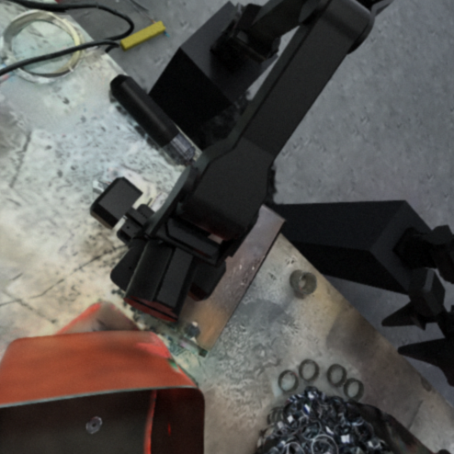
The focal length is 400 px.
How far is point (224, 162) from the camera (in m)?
0.341
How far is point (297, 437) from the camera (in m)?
0.718
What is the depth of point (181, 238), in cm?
37.2
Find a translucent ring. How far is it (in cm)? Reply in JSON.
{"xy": [9, 36], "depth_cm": 62.2}
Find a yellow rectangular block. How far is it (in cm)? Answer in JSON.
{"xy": [137, 38], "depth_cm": 129.1}
